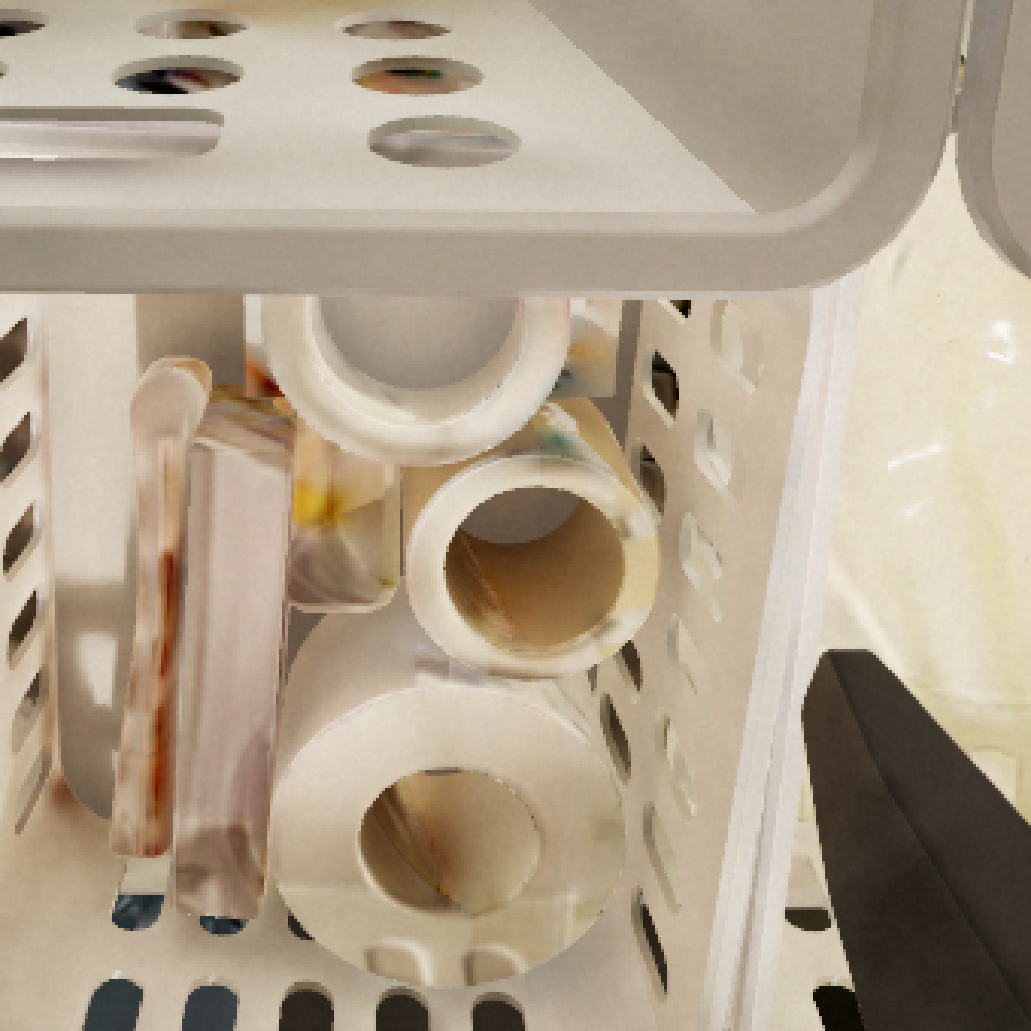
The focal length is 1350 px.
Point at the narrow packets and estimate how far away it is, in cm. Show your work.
Location: (183, 774)
Edge pixels: (190, 912), (216, 385)
Span in the image = √((216 − 190)² + (912 − 385)²) = 528 px
Physical span ≈ 9.4 cm
Distance from the camera = focal length × physical span ÷ span in the image = 1350 × 9.4 ÷ 528 = 24.0 cm
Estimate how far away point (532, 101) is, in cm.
13.9
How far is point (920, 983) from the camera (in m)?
0.102
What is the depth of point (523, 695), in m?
0.217
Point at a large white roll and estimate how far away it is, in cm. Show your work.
Location: (338, 826)
Edge pixels: (282, 720), (612, 893)
Span in the image = √((612 − 282)² + (893 − 720)²) = 373 px
Physical span ≈ 6.3 cm
Distance from the camera = focal length × physical span ÷ span in the image = 1350 × 6.3 ÷ 373 = 22.8 cm
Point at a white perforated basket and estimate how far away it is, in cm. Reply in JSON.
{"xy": [635, 101], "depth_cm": 13.9}
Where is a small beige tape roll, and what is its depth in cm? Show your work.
Location: (589, 574)
Edge pixels: (412, 608), (642, 498)
Span in the image = √((642 − 412)² + (608 − 498)²) = 255 px
Physical span ≈ 3.9 cm
Distance from the camera = focal length × physical span ÷ span in the image = 1350 × 3.9 ÷ 255 = 20.6 cm
